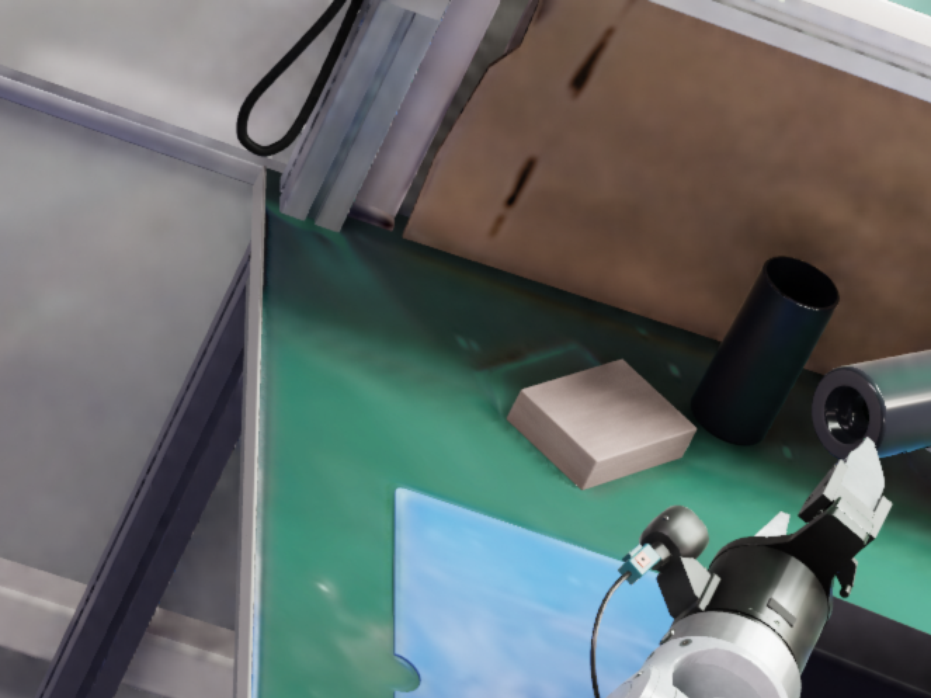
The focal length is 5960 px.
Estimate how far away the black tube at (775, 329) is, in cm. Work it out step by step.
Physical size ≈ 12.2 cm
Endpoints: (717, 438), (811, 264)
Apparent size = √((811 − 717)² + (438 − 264)²) = 198 px
Distance from the camera = focal length × physical size ÷ apparent size = 5960 × 12.2 ÷ 198 = 367.2 cm
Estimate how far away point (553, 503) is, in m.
3.57
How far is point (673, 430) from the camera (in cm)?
363.3
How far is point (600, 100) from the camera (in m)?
3.67
